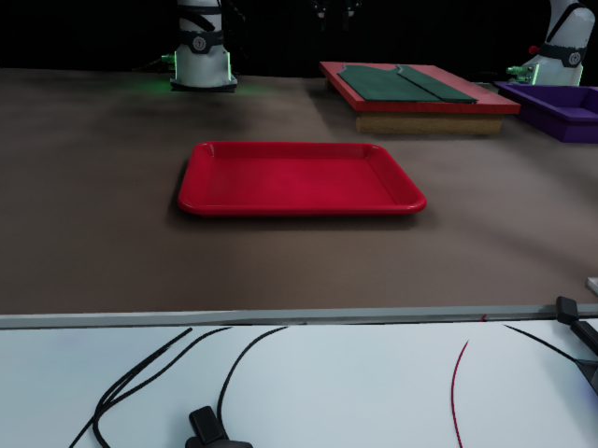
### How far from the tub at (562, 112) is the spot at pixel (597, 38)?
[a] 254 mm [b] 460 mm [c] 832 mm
[c] 832 mm

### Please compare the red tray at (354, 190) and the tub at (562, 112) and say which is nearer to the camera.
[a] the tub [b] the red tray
[b] the red tray

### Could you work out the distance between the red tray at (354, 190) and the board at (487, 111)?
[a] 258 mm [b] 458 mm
[b] 458 mm

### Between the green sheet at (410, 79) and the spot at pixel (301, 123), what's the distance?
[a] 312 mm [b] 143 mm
[a] 312 mm

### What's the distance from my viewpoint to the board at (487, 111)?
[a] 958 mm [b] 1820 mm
[a] 958 mm

